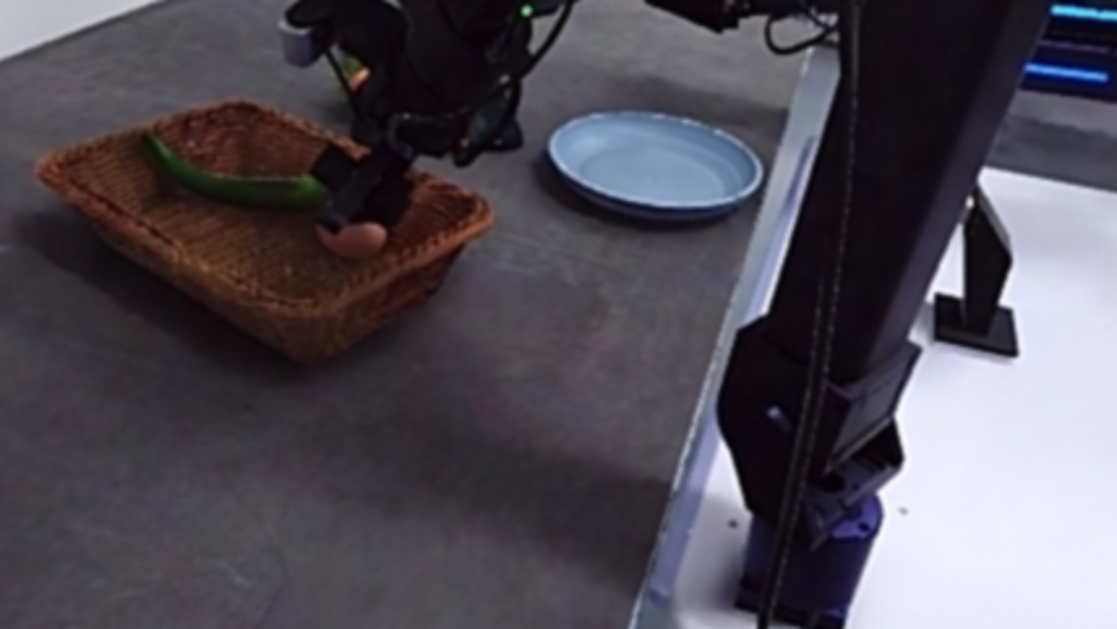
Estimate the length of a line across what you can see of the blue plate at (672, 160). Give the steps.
Physical size ≈ 19.6 cm
Edge pixels: (548, 149), (759, 184)
Size in the image = √((759 − 548)² + (184 − 149)²) = 214 px
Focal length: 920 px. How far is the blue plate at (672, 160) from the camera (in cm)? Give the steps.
Depth = focal length × physical size / size in the image = 920 × 19.6 / 214 = 84.3 cm
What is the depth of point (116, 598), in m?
0.448
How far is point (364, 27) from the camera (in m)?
0.527
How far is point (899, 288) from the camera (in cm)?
35.4
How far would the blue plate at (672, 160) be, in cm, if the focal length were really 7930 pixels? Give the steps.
Depth = focal length × physical size / size in the image = 7930 × 19.6 / 214 = 726.3 cm
